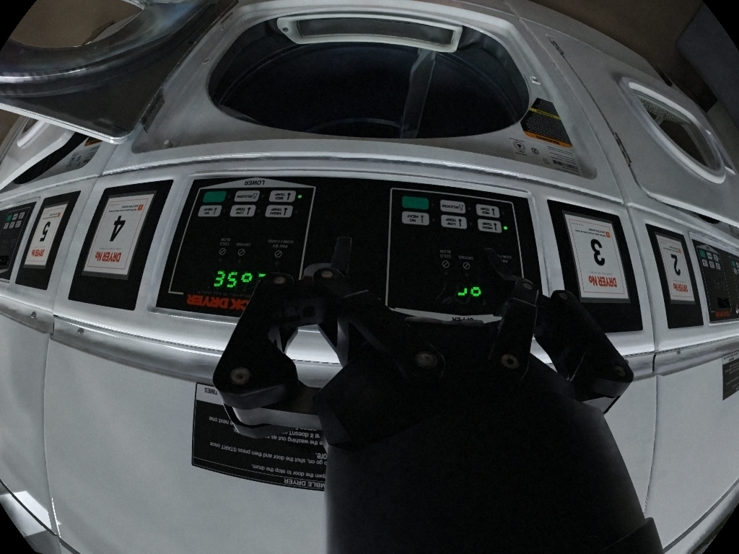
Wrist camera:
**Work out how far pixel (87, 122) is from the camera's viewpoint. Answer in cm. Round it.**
22

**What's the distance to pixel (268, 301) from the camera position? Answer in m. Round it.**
0.10

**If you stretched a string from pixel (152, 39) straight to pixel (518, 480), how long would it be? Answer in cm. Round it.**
58

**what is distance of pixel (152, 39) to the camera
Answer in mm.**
264

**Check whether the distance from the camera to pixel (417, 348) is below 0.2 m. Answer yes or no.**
yes

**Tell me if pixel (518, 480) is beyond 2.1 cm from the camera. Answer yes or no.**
yes

